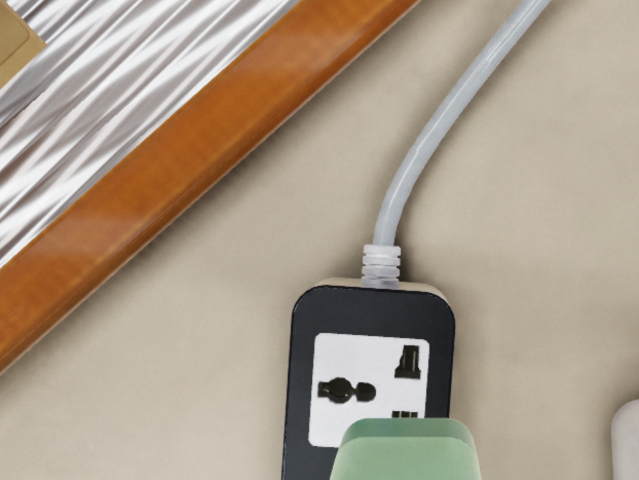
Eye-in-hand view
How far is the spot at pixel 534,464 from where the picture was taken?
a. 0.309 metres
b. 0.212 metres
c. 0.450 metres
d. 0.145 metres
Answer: b. 0.212 metres
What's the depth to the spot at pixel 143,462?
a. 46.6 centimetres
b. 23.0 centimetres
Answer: b. 23.0 centimetres
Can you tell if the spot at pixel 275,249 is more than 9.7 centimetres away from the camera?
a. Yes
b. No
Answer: a. Yes
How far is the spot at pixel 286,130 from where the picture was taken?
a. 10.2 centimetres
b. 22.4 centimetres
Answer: b. 22.4 centimetres
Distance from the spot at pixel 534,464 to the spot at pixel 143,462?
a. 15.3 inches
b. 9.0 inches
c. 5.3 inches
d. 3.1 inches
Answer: c. 5.3 inches
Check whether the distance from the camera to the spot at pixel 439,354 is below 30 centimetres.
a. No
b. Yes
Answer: b. Yes
